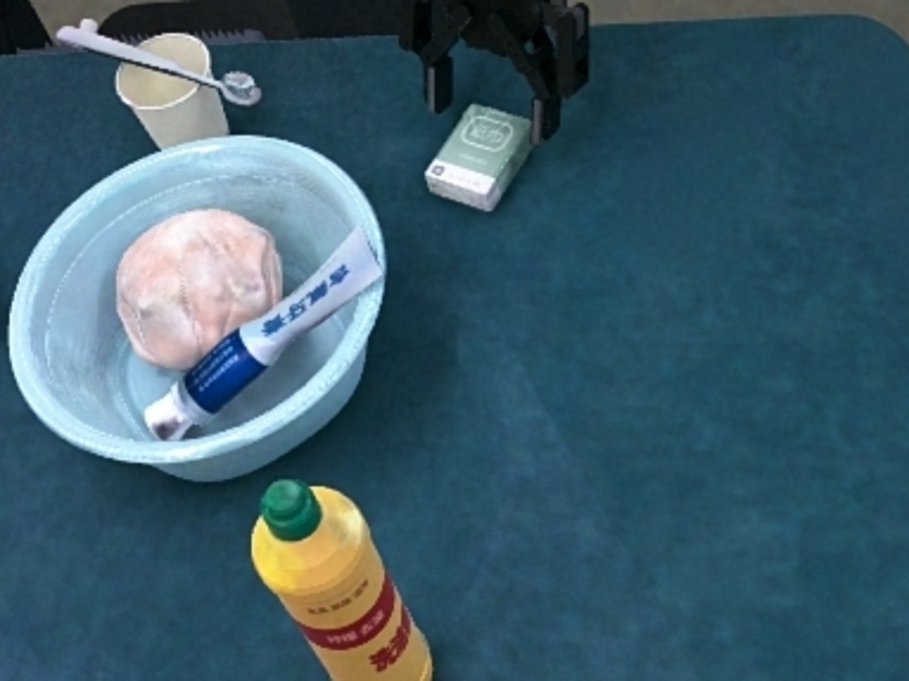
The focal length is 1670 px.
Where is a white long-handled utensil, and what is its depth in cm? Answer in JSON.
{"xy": [243, 91], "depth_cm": 117.4}
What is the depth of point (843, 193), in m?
1.14
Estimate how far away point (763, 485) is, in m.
1.05
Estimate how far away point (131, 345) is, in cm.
121.4
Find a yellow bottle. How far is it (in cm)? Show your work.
Position in the image: (359, 618)
Endpoints: (301, 632), (391, 579)
Span in the image = sqrt((391 - 301)**2 + (632 - 579)**2) = 104 px
Physical span ~ 5.8 cm
Distance = focal length * physical span / span in the image = 1670 * 5.8 / 104 = 93.1 cm
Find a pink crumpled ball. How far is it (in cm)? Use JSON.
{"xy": [212, 283], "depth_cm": 111.9}
